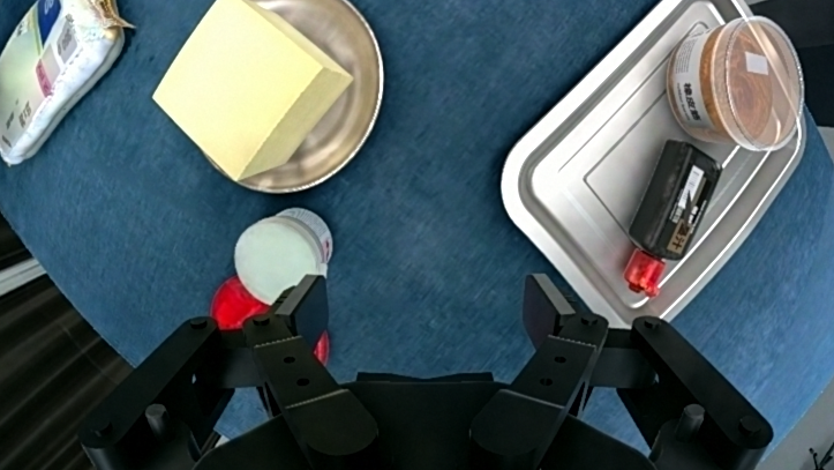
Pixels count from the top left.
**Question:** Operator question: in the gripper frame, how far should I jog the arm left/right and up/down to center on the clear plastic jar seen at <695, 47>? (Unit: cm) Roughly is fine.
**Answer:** The sideways and vertical offset from the gripper's axis to the clear plastic jar seen at <695, 47> is 17 centimeters right and 12 centimeters up.

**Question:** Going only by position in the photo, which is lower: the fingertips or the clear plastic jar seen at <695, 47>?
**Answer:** In the photo, the fingertips appear lower than the clear plastic jar seen at <695, 47>.

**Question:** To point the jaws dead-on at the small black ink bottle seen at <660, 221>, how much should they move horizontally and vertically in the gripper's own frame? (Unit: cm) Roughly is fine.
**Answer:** The gripper should go 15 centimeters right and 1 centimeter up.

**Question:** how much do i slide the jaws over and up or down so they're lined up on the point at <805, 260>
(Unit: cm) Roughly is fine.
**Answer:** Translate 39 centimeters right and 5 centimeters down.

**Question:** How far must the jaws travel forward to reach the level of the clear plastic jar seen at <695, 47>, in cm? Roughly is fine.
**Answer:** 7 centimeters forward.

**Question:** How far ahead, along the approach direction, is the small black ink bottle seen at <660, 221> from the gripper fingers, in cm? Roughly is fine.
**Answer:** About 7 centimeters.

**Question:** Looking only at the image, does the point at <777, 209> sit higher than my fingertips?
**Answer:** Yes.

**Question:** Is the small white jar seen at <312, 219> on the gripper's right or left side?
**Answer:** The small white jar seen at <312, 219>? left.

